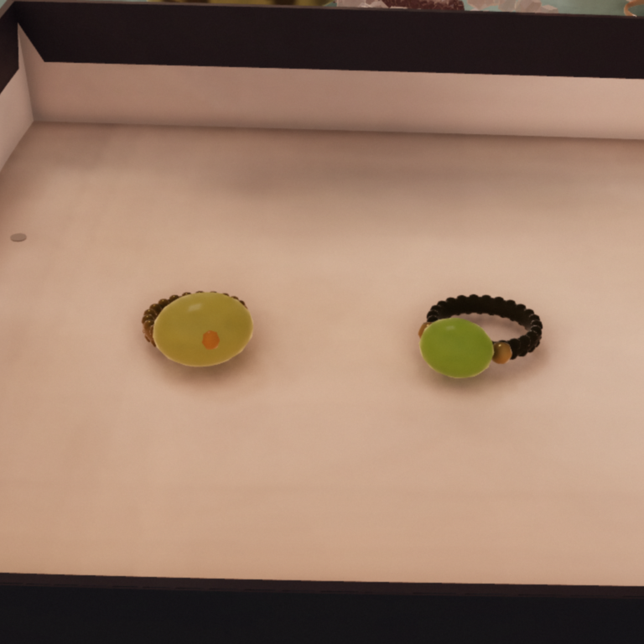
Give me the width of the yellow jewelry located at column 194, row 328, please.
1.3 cm.

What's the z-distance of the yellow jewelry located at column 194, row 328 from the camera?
23.7 cm.

